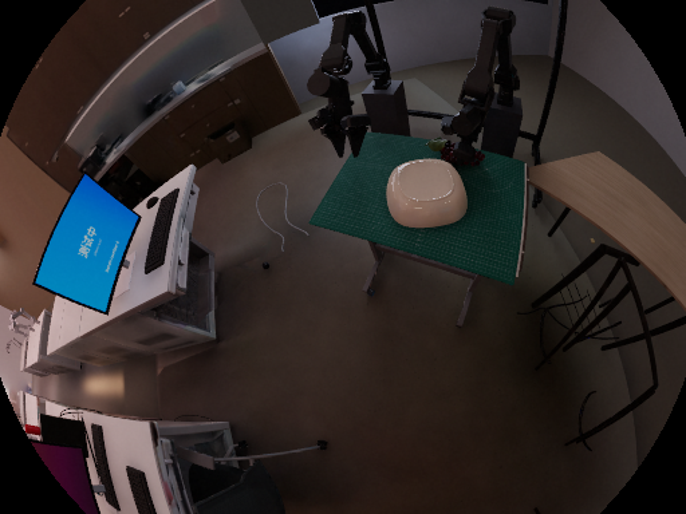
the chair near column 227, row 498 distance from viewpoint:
17.9 inches
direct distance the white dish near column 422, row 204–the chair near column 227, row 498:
41.6 inches
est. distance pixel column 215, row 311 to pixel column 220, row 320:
3.9 inches
